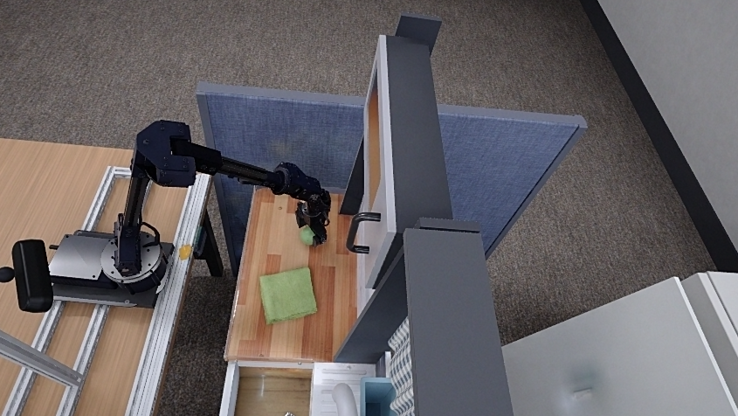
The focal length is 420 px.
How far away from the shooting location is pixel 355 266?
0.939 meters

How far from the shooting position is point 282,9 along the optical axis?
2275mm

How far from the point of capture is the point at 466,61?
89.56 inches

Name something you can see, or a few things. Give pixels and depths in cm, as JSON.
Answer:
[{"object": "green towel", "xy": [296, 296], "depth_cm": 87.3}, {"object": "door", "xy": [379, 206], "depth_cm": 48.3}]

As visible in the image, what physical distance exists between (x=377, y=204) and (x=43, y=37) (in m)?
2.186

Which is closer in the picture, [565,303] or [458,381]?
[458,381]

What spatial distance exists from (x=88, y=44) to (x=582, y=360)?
7.519 ft

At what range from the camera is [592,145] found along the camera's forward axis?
206.8 centimetres

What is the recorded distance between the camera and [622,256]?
173.7 cm

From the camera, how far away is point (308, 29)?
2215 mm

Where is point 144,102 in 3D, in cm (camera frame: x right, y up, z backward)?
(-95.5, 44.9, -177.2)

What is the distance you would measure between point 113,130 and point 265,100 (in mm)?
1170

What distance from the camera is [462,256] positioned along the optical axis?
1.261 ft

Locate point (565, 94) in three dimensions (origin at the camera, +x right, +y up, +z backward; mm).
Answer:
(1037, 598, -2251)

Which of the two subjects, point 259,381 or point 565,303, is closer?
point 259,381

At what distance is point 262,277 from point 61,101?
1451 mm

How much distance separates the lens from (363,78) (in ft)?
6.804

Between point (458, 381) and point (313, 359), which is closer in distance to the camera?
point (458, 381)
